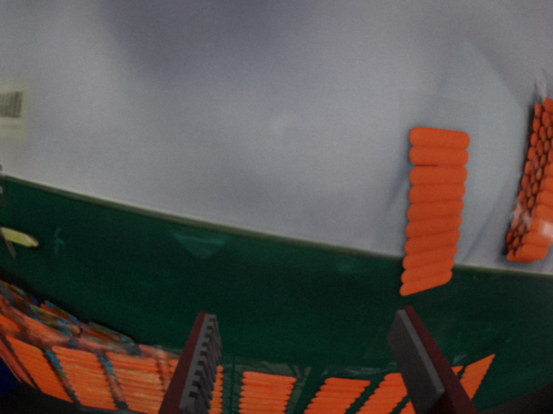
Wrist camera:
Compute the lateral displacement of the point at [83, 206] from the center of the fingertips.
19.6 centimetres left.

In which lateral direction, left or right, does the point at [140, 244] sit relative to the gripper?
Left.

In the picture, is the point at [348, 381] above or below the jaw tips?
Below.

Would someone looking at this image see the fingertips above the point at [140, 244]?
No.

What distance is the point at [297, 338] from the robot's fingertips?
17.6 centimetres.

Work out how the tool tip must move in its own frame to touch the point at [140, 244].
13.6 centimetres left; 3.1 centimetres down; 12.2 centimetres forward.

